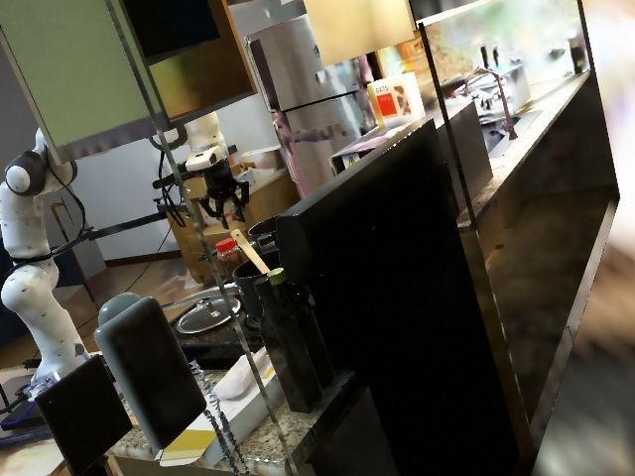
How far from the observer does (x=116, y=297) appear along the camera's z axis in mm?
871

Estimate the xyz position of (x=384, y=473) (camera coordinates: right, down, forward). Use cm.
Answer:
(13.8, 48.7, 130.9)

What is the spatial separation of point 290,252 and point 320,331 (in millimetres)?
182

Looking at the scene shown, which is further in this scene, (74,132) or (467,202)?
(467,202)

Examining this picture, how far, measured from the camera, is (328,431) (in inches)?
46.77

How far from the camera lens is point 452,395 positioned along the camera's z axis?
5.698ft

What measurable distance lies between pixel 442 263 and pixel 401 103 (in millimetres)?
681

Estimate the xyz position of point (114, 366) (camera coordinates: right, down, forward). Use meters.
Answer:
(-0.259, 0.164, 0.809)

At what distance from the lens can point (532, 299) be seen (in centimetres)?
290.5

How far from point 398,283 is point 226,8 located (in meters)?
0.740

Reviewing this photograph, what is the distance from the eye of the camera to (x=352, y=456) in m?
1.220

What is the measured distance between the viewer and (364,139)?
2189mm

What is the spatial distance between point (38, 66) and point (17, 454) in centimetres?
113.6

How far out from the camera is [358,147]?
6.821 ft

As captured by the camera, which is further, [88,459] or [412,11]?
[412,11]

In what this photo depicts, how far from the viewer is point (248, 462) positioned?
3.679 feet

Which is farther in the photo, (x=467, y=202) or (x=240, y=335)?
(x=467, y=202)
